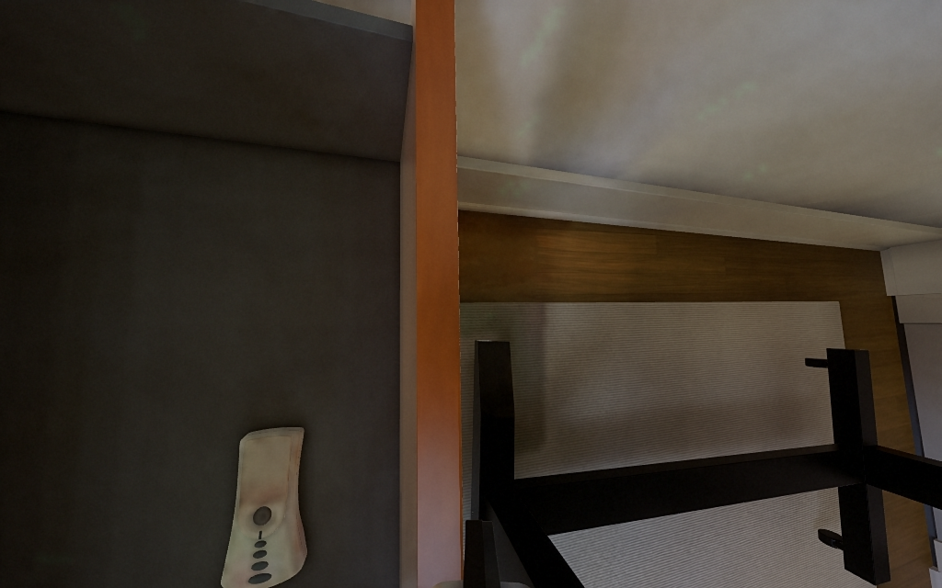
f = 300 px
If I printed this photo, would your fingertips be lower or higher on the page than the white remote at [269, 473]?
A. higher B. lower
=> B
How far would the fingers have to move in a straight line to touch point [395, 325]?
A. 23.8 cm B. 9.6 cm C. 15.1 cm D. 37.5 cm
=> A
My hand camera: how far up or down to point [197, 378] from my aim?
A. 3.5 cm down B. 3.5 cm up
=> B
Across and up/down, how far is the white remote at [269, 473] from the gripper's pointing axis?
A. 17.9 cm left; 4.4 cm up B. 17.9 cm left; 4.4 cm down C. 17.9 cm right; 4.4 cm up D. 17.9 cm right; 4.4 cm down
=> B
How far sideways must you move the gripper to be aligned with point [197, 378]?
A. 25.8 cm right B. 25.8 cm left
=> B
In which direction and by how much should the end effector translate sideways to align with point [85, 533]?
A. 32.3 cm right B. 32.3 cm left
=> B
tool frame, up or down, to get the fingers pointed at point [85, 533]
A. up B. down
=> B
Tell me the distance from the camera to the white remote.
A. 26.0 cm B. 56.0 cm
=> A
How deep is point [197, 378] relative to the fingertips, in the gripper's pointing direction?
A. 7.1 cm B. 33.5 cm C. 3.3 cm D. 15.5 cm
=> D
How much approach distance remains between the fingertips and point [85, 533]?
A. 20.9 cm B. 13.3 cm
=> B
